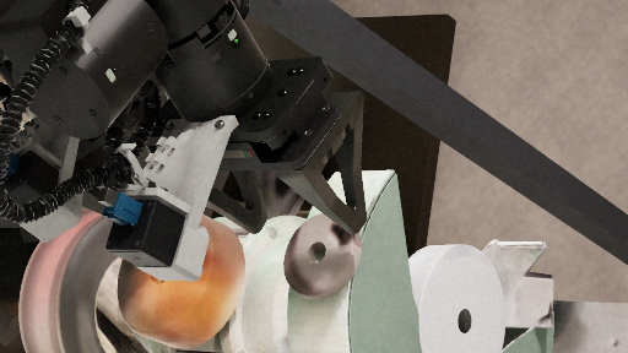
extra depth of pixel (99, 308) over pixel (296, 248): 228 mm
farther from camera (pixel (493, 278) vs pixel (509, 153)): Pixel (509, 153)
the thick washer seen at (331, 281) depth (from camera): 890 mm
pixel (15, 121) distance from viewpoint: 692 mm
pixel (472, 155) compared to pixel (75, 199), nearer: Pixel (75, 199)
measured distance pixel (296, 248) to the thick washer seen at (331, 281): 40 mm
range pixel (493, 278) to pixel (75, 199): 287 mm
pixel (15, 121) ↔ pixel (472, 155) distance: 1203 mm
